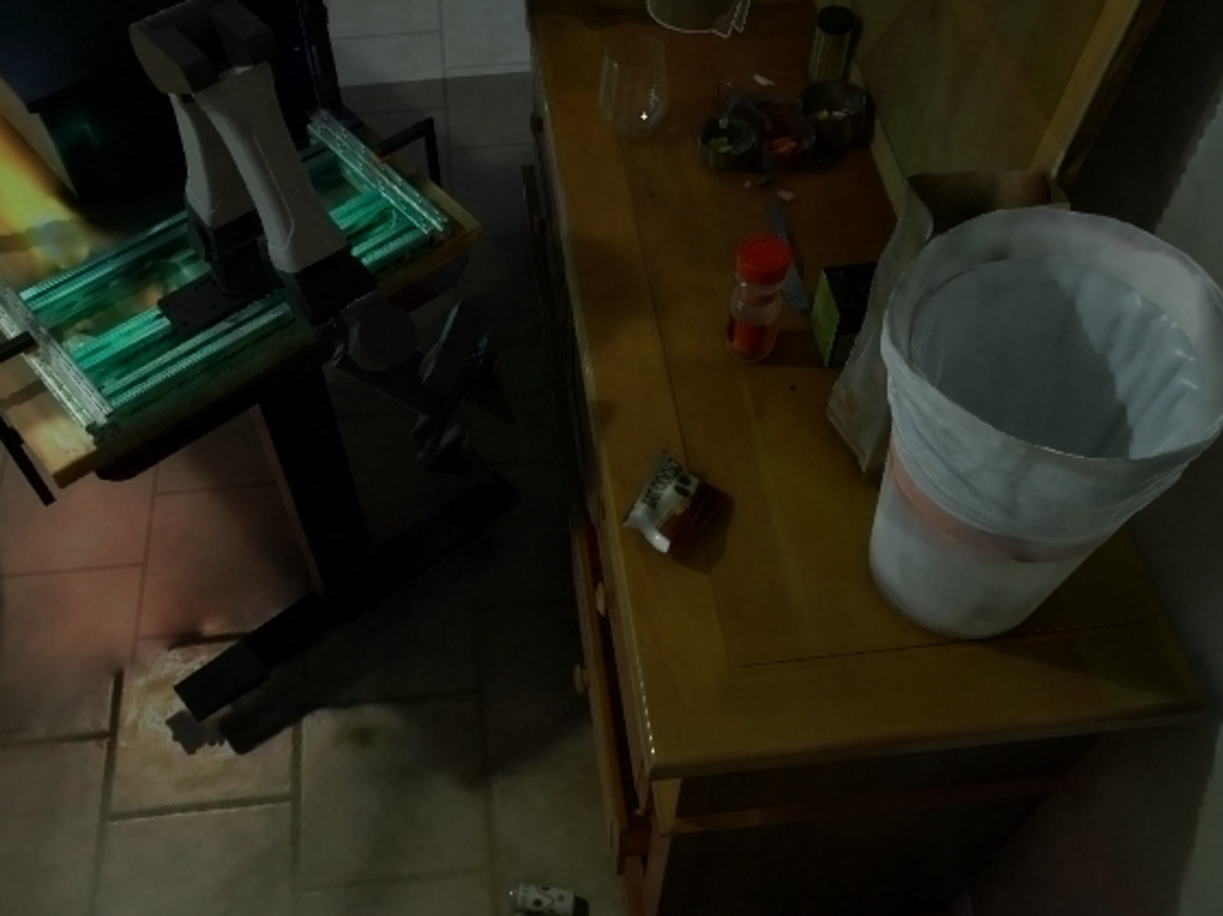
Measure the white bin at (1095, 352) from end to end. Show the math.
True size ≈ 31.7 cm
Edge pixels: (874, 525), (1176, 248)
Size in the image = √((1176 − 874)² + (525 − 248)²) = 410 px
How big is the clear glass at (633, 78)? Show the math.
True size ≈ 12.1 cm
Edge pixels: (633, 33), (633, 139)
Size in the image = 139 − 33 = 106 px
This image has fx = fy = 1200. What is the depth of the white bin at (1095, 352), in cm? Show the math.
Distance = focal length × true size / size in the image = 1200 × 31.7 / 410 = 92.8 cm
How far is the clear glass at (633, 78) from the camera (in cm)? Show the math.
Distance = focal length × true size / size in the image = 1200 × 12.1 / 106 = 137.0 cm
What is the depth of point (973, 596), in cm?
101.0
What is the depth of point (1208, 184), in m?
1.00
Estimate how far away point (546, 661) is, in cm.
205.6
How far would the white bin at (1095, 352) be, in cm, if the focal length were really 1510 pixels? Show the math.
Distance = focal length × true size / size in the image = 1510 × 31.7 / 410 = 116.7 cm
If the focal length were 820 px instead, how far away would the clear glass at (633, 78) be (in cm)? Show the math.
Distance = focal length × true size / size in the image = 820 × 12.1 / 106 = 93.6 cm
